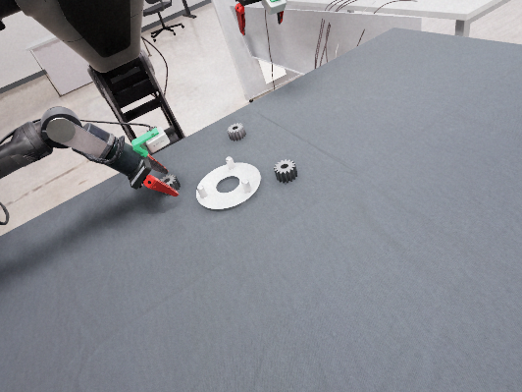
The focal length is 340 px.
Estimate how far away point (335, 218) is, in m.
0.550
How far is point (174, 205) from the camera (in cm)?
69.7
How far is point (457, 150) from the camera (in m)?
0.589
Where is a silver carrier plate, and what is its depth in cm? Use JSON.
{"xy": [247, 191], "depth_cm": 64.6}
